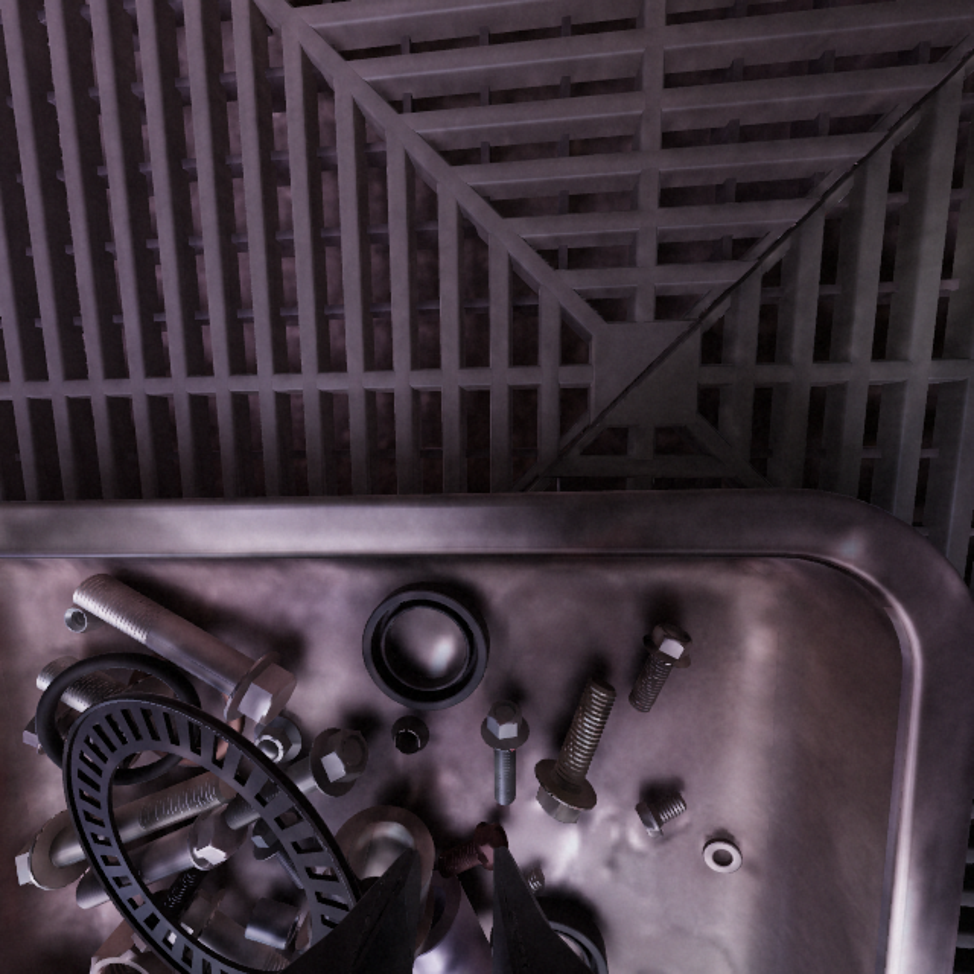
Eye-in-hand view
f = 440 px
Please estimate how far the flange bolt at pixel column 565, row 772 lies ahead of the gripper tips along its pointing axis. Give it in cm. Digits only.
1.7
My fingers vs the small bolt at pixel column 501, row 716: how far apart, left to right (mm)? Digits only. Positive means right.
+11
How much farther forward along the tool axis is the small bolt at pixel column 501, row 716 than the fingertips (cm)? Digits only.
2.3
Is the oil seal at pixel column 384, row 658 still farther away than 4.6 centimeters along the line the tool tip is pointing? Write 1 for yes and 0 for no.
0
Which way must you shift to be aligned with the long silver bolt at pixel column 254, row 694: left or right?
left
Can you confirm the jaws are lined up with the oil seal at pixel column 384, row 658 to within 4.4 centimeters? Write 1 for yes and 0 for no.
1
